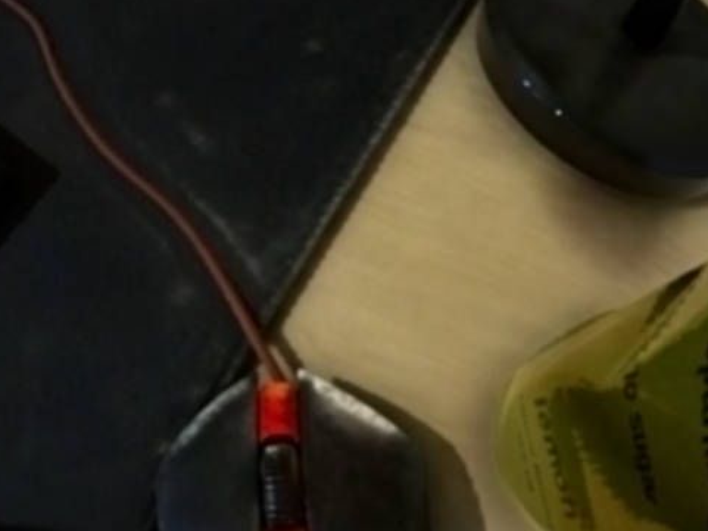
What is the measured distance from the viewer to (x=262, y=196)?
0.502 feet

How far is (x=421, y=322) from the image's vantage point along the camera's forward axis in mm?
147

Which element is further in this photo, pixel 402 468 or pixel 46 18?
pixel 46 18

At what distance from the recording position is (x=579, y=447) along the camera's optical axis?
79 mm

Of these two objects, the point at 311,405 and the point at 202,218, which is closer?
the point at 311,405

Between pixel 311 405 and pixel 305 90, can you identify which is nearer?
pixel 311 405

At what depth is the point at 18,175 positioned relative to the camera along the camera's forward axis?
15.6 centimetres

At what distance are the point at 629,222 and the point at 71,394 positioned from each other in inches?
7.07

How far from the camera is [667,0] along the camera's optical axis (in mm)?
139

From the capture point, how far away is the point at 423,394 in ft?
0.460

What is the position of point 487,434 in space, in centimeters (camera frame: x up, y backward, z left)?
(-4.5, -13.7, -3.7)

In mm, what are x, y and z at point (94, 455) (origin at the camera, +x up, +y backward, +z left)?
(-50, -126, 70)

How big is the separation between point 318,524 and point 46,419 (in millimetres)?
86

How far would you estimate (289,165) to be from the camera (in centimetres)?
15.7

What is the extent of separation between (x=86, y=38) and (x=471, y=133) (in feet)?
0.486

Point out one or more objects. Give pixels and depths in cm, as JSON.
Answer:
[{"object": "thin reddish-brown cable", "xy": [239, 308], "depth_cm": 13.8}, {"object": "black desk lamp", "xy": [546, 28], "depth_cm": 16.0}, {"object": "black computer mouse", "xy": [246, 496], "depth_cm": 10.4}]

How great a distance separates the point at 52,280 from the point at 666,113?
20.0 centimetres

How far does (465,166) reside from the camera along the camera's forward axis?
0.165 m
